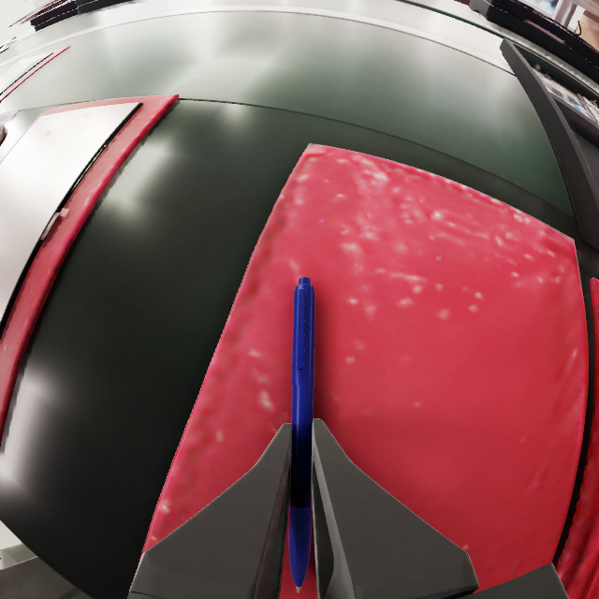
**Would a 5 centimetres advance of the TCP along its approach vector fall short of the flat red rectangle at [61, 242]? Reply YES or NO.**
YES

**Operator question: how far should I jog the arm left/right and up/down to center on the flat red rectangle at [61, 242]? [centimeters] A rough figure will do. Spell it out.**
left fifteen centimetres, up seven centimetres

